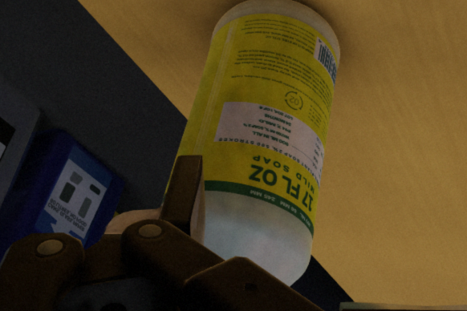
How far must you still advance to be level with point (364, 88)? A rough figure will do. -> Approx. 6 inches
What vertical jog, in the tool frame, puts the fingertips in line with point (404, 256)? A rough figure will do. -> 9 inches down
Operator check: point (404, 256) left or right of TCP? -> Right
how much further does the gripper need to advance to be level with point (404, 256)
A rough figure will do. -> Approx. 11 inches
Is point (364, 88) to the gripper's left or to its right? -> Right
